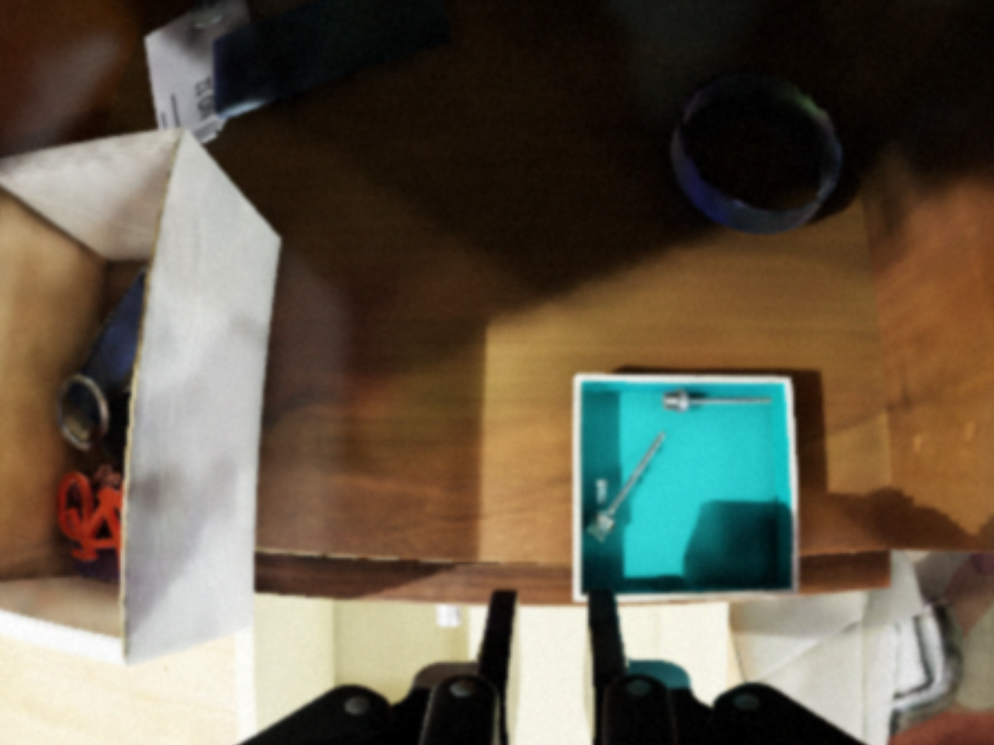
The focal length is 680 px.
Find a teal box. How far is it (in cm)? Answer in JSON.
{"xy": [714, 489], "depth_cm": 22.3}
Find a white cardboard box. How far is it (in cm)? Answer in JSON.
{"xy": [7, 465], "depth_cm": 17.6}
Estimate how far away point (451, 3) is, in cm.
26.6
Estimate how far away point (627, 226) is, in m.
0.244
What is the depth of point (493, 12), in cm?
26.6
